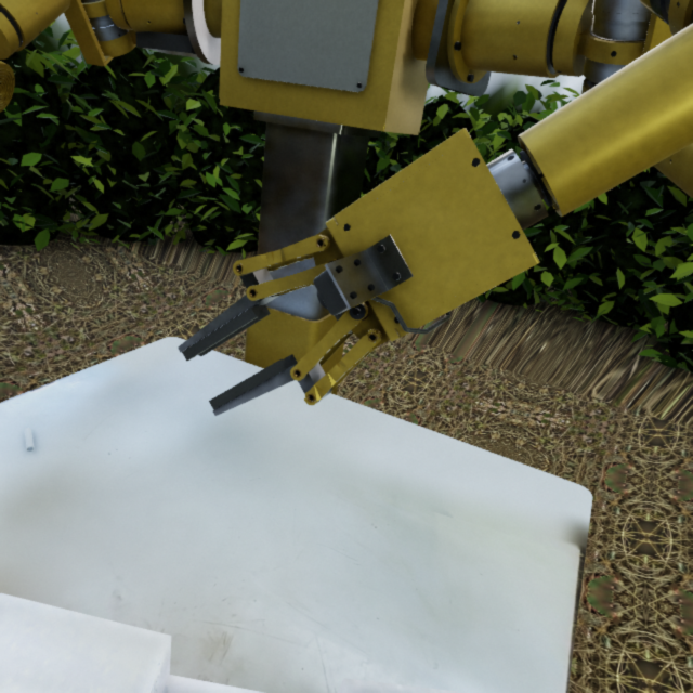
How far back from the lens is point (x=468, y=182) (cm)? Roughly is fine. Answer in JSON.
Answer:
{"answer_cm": 27}
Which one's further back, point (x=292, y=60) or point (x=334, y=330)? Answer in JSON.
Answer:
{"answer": "point (x=292, y=60)"}
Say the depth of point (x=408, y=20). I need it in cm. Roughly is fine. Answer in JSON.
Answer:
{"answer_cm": 72}
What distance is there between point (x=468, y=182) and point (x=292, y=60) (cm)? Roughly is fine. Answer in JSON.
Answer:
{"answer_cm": 63}
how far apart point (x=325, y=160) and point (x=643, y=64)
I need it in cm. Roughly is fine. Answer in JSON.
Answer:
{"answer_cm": 63}
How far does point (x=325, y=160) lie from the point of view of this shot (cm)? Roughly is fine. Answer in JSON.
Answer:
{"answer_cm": 82}
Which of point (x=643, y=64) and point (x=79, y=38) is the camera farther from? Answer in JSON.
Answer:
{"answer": "point (x=79, y=38)"}
